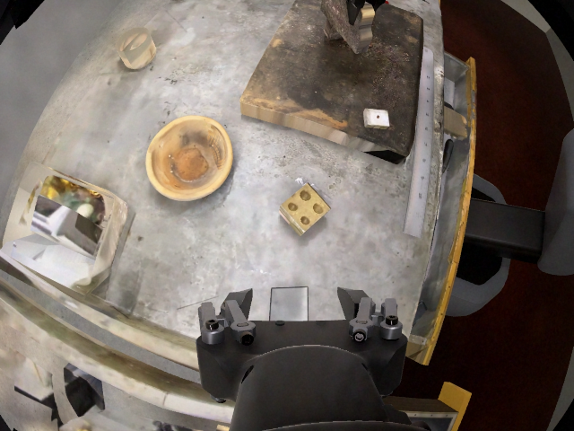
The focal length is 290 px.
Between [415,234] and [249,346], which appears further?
[415,234]

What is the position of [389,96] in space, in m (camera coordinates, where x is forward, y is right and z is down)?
(0.331, 0.131, -0.152)

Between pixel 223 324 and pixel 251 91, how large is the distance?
0.263 metres

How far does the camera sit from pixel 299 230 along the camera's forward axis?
0.293 metres

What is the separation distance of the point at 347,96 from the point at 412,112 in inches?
3.44

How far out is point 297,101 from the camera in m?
0.317

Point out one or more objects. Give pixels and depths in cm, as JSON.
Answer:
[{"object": "small beige cylinder", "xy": [140, 55], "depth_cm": 32.0}, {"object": "cream-yellow bowl", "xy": [186, 175], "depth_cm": 31.1}, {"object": "steel ruler", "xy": [416, 191], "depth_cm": 33.3}]

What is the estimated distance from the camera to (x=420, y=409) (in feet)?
1.400

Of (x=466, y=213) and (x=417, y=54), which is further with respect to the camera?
(x=466, y=213)

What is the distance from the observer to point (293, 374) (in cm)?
7.0

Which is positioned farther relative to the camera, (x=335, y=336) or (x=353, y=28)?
(x=353, y=28)

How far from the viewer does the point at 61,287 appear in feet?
0.807

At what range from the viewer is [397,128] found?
32.0cm

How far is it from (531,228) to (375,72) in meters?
0.658

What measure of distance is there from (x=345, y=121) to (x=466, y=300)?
0.779 m

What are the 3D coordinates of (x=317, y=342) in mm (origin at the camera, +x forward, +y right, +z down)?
(113, 13, 54)

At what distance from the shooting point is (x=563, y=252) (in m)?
0.455

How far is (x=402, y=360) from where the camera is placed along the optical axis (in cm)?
10.7
